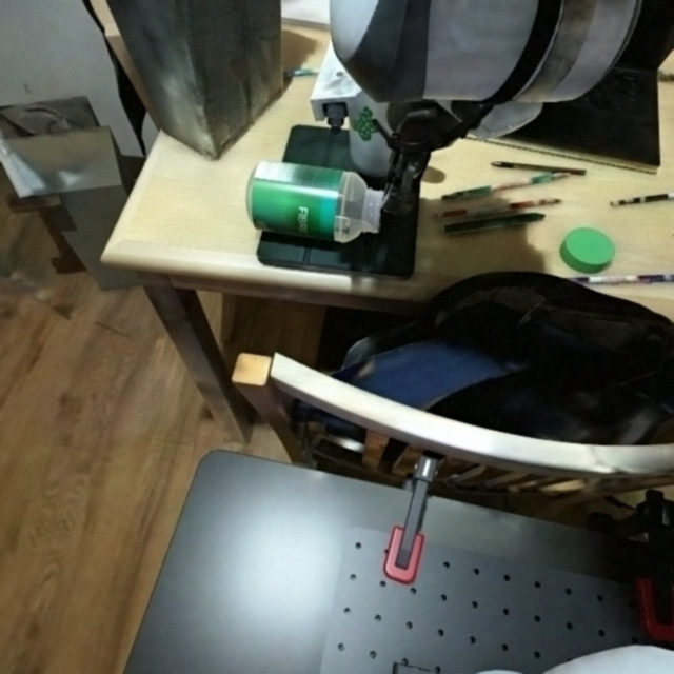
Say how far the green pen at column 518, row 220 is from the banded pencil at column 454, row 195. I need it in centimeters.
Roughly 9.0 centimeters.
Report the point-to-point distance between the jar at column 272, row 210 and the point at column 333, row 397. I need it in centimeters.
Roughly 25.6 centimeters.
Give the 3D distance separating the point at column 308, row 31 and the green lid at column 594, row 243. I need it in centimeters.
Roughly 61.5 centimeters.
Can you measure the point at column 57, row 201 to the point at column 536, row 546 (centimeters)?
Roughly 122.7 centimeters.
